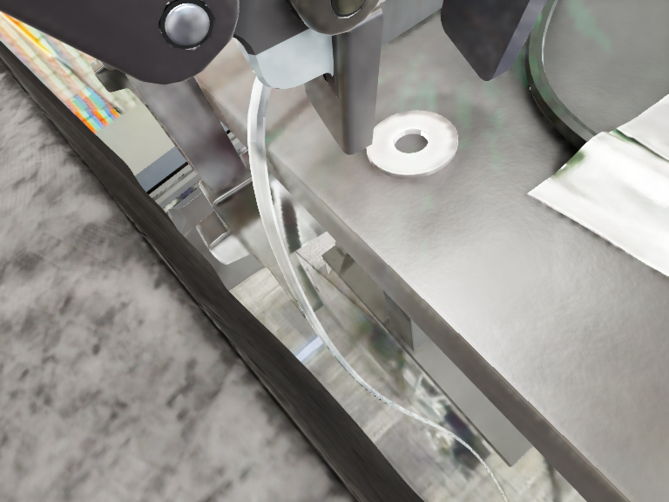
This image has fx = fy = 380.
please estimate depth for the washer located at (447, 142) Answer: 3.6 in.
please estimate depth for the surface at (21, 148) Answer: 6.9 in.
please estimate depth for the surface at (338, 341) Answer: 39.7 in.
